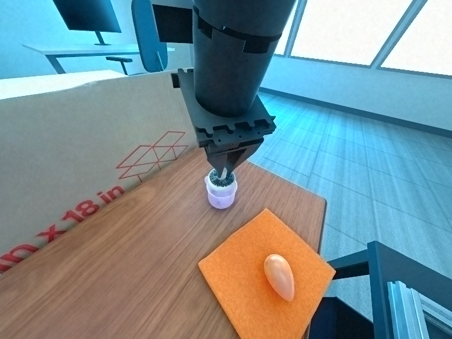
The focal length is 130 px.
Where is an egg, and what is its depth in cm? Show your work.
Location: (275, 268)
Edge pixels: (270, 283), (291, 272)
Size in pixels = sqrt((291 - 270)^2 + (283 - 272)^2) = 24 px
True size: about 2.8 cm
Depth = focal length * true size / size in pixels = 130 * 2.8 / 24 = 15.2 cm
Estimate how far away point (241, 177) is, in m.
0.297
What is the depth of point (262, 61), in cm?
8.2
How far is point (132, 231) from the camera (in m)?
0.206
